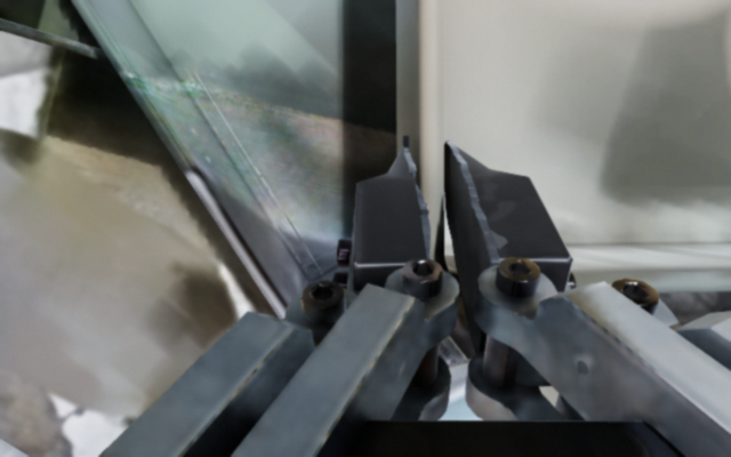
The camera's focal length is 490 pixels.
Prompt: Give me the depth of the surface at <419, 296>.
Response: 63 millimetres.

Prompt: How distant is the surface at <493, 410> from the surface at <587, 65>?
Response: 140 millimetres.

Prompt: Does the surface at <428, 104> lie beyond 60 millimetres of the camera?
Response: Yep.

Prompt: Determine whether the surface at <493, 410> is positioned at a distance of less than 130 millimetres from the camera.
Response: Yep.

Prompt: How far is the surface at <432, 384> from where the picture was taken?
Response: 73 millimetres.

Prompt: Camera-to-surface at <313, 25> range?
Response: 268 millimetres.

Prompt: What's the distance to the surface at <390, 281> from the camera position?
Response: 66 millimetres.

